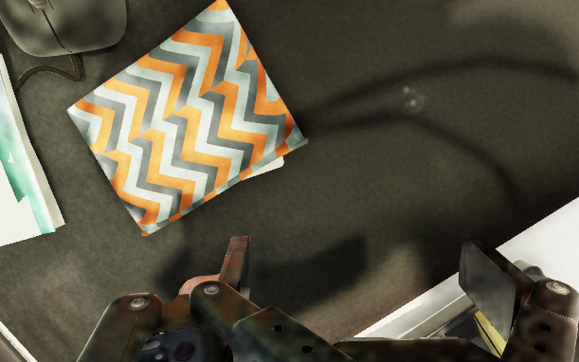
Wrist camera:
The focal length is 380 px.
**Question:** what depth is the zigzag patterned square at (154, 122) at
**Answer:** Approx. 192mm

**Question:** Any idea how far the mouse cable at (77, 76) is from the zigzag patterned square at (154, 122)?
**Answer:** Approx. 48mm

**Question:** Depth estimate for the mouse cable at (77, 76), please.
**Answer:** Approx. 196mm

